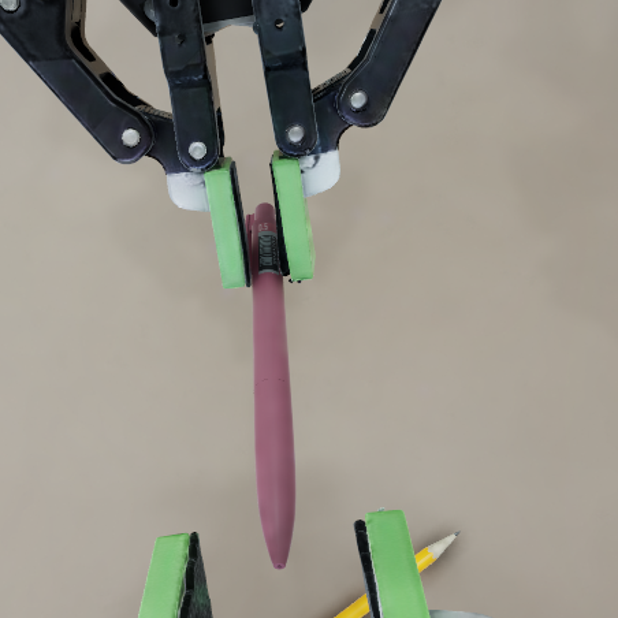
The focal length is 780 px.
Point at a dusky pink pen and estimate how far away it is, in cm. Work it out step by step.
Position in the image: (279, 432)
Opposite edges: (253, 386), (290, 385)
Apparent size = √((290 - 253)² + (386 - 385)²) = 37 px
Physical size ≈ 1.0 cm
Distance from the camera = focal length × physical size / apparent size = 780 × 1.0 / 37 = 21.1 cm
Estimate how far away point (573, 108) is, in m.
0.41
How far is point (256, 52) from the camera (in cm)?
44.7
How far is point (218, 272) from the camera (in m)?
0.42
